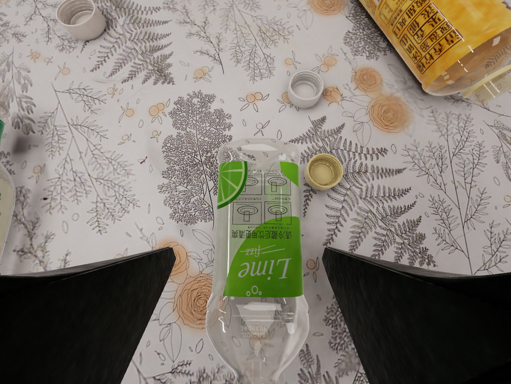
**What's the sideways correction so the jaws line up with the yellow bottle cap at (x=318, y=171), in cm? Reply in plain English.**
The left/right gap between the gripper fingers and the yellow bottle cap at (x=318, y=171) measures 6.2 cm right.

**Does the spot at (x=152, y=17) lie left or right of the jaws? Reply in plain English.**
To bring the tool in line with the spot at (x=152, y=17), nudge it left.

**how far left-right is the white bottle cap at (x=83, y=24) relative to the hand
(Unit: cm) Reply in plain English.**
Compared with the fingertips, the white bottle cap at (x=83, y=24) sits off to the side by 17.0 cm left.

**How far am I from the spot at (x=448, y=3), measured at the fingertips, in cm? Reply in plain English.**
The Euclidean distance from the gripper fingertips to the spot at (x=448, y=3) is 23.1 cm.

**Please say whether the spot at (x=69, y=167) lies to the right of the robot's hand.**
Nope

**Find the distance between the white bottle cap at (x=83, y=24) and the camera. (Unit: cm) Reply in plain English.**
Relative to the camera, the white bottle cap at (x=83, y=24) sits at a depth of 20.4 cm.

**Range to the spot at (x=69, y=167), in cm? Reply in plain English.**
The depth at the spot at (x=69, y=167) is 18.8 cm.

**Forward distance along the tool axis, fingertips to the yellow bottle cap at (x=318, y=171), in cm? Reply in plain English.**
The forward offset of the yellow bottle cap at (x=318, y=171) from the gripper's fingertips along the gripper's axis is 7.8 cm.

